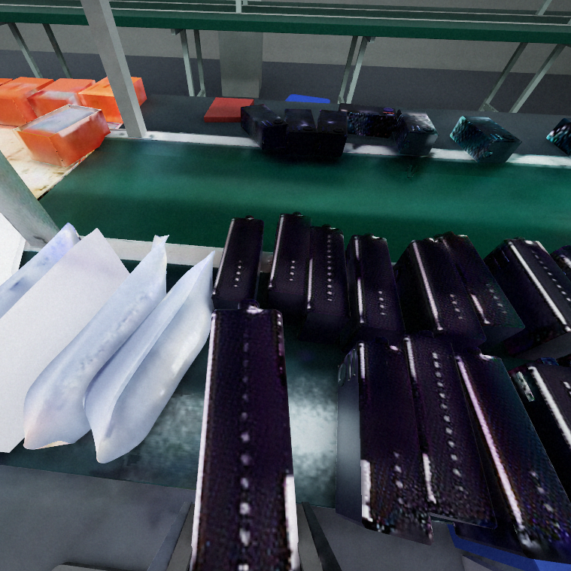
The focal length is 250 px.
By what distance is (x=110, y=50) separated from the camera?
1.758 ft

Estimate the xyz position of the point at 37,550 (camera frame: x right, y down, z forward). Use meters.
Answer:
(-0.769, 0.825, 0.557)

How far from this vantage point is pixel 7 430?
18.2 cm

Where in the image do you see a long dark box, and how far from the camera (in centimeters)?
[252,494], 10.3 centimeters

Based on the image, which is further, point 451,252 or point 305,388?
point 451,252

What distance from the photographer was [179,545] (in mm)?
89

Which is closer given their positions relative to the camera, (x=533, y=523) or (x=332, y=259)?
(x=533, y=523)

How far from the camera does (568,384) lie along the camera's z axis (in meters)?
0.26

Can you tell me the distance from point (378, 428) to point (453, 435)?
6.0 cm

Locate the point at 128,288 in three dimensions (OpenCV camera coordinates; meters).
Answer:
(-0.171, 0.007, 0.241)

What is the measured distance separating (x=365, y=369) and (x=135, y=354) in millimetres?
211

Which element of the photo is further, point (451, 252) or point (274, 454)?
point (451, 252)

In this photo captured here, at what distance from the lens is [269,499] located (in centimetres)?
10.3

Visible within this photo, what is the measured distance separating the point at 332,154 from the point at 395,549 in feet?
3.86

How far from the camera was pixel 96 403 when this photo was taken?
0.17 meters

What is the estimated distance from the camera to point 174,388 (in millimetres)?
238

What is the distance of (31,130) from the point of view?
0.53 metres

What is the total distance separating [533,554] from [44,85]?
1291mm
